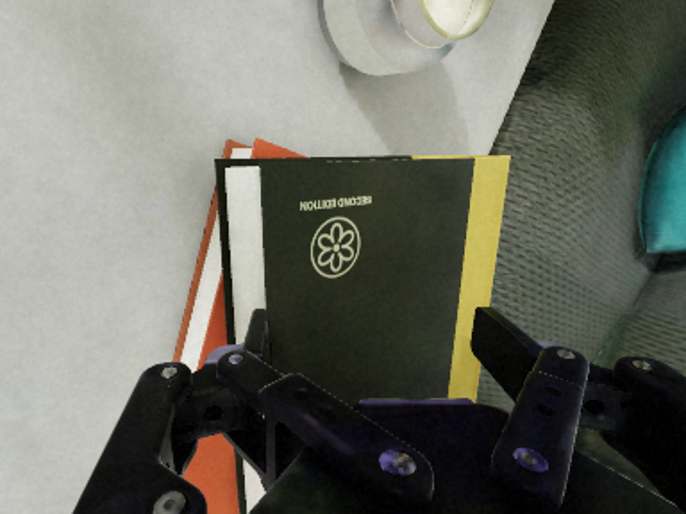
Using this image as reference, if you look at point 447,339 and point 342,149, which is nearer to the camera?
point 447,339

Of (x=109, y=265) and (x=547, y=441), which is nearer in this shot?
(x=547, y=441)

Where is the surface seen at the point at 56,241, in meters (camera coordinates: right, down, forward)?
(-0.141, -0.007, 0.164)

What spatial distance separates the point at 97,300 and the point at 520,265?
46.2 centimetres

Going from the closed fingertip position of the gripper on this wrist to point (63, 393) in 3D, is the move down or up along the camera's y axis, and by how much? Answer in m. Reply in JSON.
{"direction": "down", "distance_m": 0.047}

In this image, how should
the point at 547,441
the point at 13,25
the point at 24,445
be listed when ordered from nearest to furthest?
the point at 547,441 < the point at 13,25 < the point at 24,445

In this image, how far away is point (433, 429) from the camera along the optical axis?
3.46 inches

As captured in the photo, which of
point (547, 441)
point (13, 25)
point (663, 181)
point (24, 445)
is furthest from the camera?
point (663, 181)

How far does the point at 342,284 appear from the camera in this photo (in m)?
0.16

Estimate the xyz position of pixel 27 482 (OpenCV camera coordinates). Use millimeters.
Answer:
(-171, 123, 180)

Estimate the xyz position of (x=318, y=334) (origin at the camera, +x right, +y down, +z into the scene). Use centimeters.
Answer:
(-1.1, 3.3, 15.6)

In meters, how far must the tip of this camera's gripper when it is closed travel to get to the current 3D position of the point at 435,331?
0.06

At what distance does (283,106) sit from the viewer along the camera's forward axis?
218 mm

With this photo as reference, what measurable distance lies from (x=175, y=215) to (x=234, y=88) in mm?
78

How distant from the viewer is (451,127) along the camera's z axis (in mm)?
310

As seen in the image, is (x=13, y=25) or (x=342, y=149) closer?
(x=13, y=25)

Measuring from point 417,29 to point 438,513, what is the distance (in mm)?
193

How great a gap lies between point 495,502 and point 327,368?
0.10 metres

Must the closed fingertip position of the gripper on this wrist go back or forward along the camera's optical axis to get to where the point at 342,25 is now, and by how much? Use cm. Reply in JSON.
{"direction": "forward", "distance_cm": 2.3}

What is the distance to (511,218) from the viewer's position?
0.45 meters

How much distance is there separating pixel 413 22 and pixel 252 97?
9.2cm

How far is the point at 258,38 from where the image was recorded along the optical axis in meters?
0.20

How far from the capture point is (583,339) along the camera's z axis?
2.234ft

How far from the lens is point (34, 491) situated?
184 millimetres

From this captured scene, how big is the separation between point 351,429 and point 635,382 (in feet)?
0.28

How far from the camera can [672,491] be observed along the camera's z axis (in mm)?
101

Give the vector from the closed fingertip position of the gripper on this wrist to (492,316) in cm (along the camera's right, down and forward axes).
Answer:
(4.7, -0.3, -2.3)
